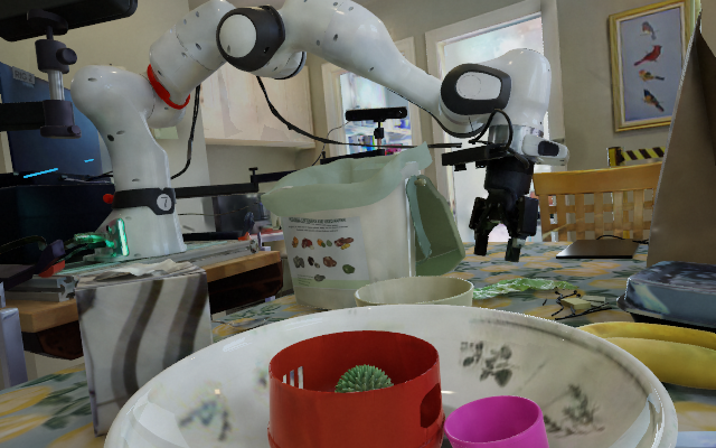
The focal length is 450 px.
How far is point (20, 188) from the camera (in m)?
0.932
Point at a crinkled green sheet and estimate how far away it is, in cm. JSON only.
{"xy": [519, 285], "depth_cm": 75.0}
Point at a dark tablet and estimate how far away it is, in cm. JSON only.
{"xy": [615, 251], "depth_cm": 99.2}
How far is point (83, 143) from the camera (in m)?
1.246
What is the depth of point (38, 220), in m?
0.960
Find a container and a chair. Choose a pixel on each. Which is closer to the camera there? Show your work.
Container: at (349, 174), depth: about 86.3 cm
Chair: at (578, 180), depth: about 159.5 cm
Comparison: 86.3 < 159.5
Closer: container
